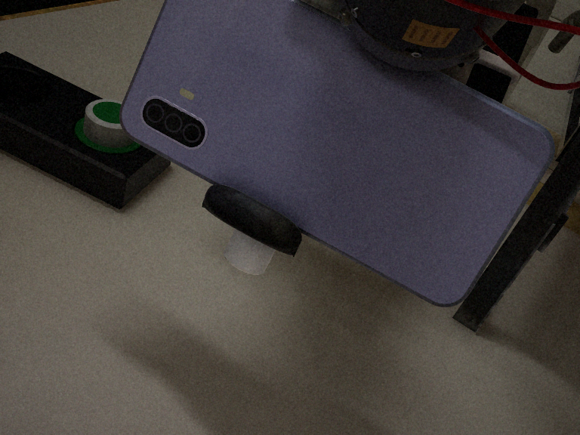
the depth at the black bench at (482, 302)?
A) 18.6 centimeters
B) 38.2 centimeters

B

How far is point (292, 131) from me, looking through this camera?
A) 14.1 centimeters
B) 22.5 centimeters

B

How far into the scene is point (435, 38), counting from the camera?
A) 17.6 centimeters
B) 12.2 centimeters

A

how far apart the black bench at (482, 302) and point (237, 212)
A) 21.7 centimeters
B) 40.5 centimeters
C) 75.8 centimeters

A

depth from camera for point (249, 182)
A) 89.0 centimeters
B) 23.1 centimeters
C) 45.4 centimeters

B

